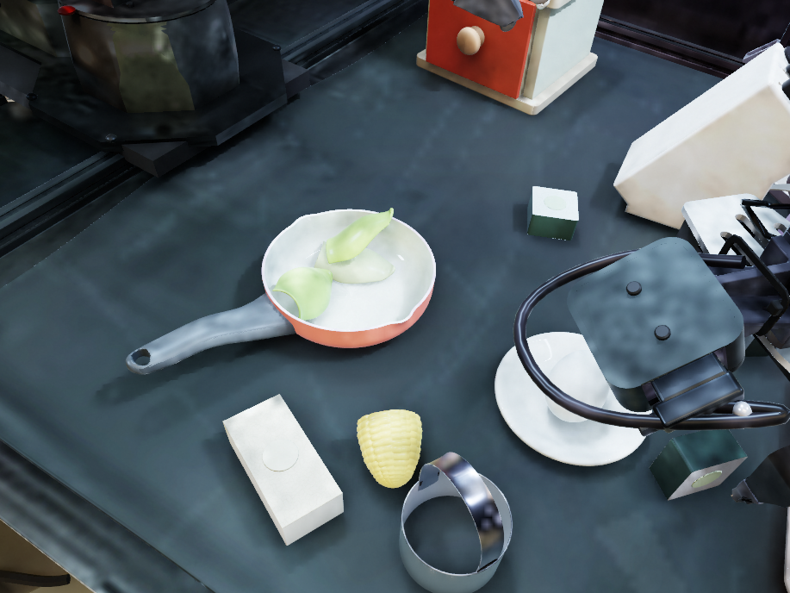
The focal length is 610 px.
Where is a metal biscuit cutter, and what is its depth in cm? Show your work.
Location: (433, 477)
Endpoints: (404, 502), (503, 554)
Size in pixels = √((503 − 404)² + (554 − 502)²) = 112 px
Actual size ≈ 5.8 cm
Depth = focal length × actual size ÷ size in pixels = 610 × 5.8 ÷ 112 = 31.6 cm
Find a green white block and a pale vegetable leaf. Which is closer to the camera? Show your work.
Green white block: at (562, 208), depth ≈ 48.2 cm
Pale vegetable leaf: at (378, 266), depth ≈ 43.5 cm
Compare the depths: 43.5 < 48.2
Closer to the camera: pale vegetable leaf
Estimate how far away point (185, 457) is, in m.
0.343
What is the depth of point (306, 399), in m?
0.374
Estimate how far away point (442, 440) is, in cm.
36.4
